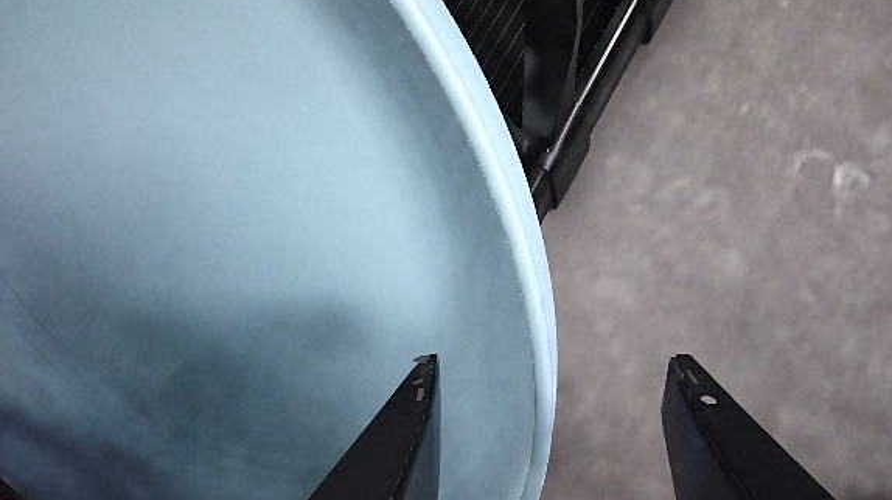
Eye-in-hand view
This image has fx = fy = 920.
the point at (766, 129) fingertip range (metres):
0.164
the point at (620, 177) depth (from camera) (metres):
0.270
the point at (620, 177) left/right of gripper:
right
